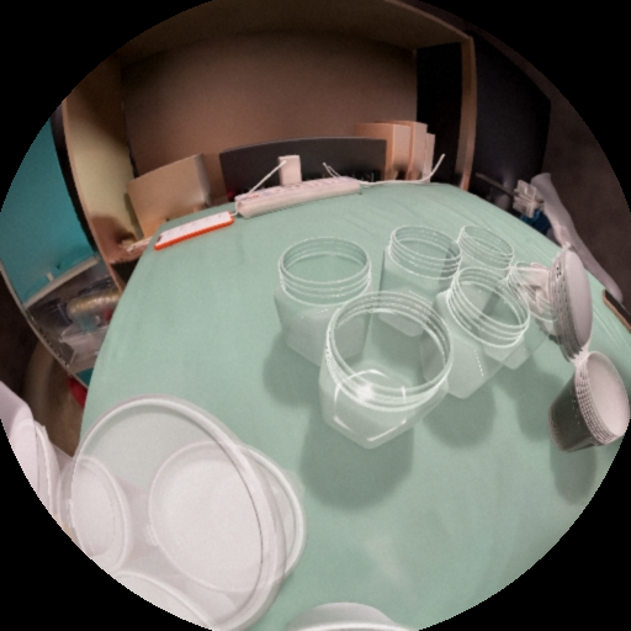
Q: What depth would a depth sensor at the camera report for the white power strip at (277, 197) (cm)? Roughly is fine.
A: 36 cm
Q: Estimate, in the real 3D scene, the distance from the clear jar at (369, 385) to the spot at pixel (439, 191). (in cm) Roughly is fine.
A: 63 cm
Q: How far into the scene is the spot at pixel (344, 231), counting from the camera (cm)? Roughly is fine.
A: 30 cm
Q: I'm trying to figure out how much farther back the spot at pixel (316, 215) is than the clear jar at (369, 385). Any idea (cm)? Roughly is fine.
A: 28 cm
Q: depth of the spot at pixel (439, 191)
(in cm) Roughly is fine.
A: 49 cm
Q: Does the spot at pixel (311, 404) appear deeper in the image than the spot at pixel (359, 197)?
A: no
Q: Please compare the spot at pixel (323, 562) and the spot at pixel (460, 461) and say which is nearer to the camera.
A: the spot at pixel (323, 562)
